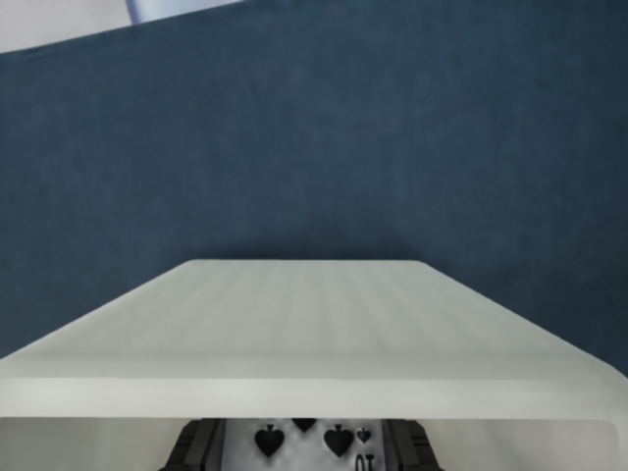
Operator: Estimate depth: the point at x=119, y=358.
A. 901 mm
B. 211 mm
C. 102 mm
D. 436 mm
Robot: C
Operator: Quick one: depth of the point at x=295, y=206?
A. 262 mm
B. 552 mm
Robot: A
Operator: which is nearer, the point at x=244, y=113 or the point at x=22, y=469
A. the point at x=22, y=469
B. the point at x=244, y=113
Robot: A
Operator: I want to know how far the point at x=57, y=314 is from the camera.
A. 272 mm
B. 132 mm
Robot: A
